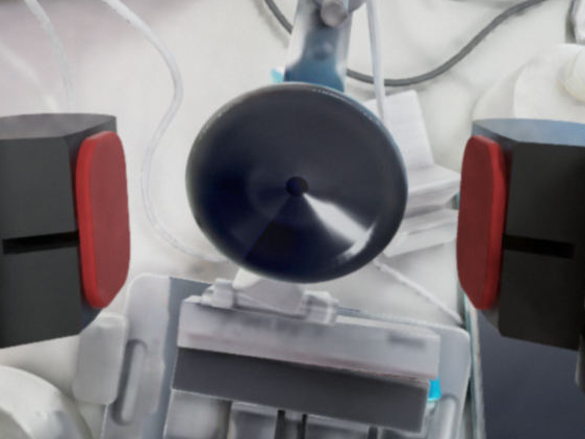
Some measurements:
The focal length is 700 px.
The small white scrap at 583,9 closer than 20 centimetres to the lens?
Answer: no
How far from the camera would you say the spot at pixel 293,152 is? Report lengths in centimetres. No need to be exact.
Answer: Looks like 18 centimetres.
Can you tell how far the white cable at 146,191 is from the camera? Report lengths in centimetres. No need to be exact.
Answer: It's roughly 30 centimetres from the lens.
Give me the depth of the spot at pixel 387,364. Report lengths in centimetres. No need to be exact.
Answer: I'd estimate 26 centimetres.
